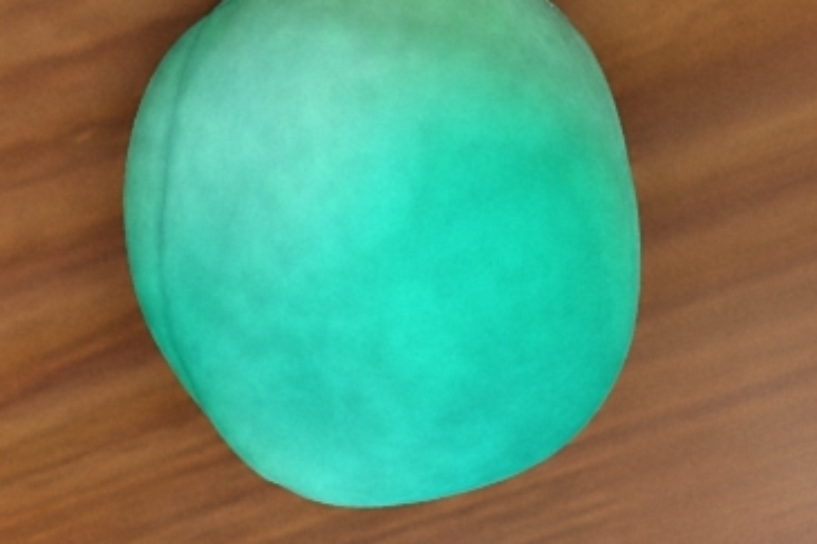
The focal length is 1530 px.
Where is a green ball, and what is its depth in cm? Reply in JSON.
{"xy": [406, 124], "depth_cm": 15.6}
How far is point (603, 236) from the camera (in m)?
0.168
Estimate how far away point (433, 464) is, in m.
0.172
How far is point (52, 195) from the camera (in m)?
0.224
